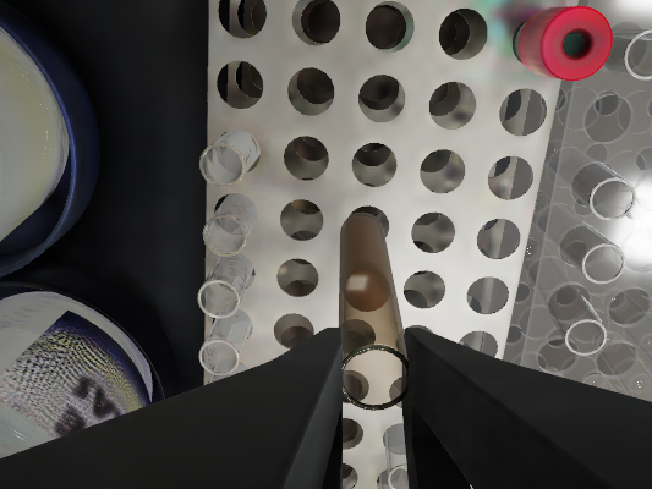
Q1. Can you tell how far the red capped tube at (x=542, y=51) is from the camera (centimeters)?
A1. 12.7 cm.

Q2. is the test tube at (x=360, y=276) behind the spot at pixel (x=376, y=476) depth-wise
Answer yes or no.
A2. No.

Q3. How far back from the lens is the spot at pixel (x=103, y=10) (centimeters)?
A3. 21.5 cm.

Q4. What's the distance to the spot at pixel (x=302, y=89) from the camera position (centimeters)?
A4. 21.2 cm.

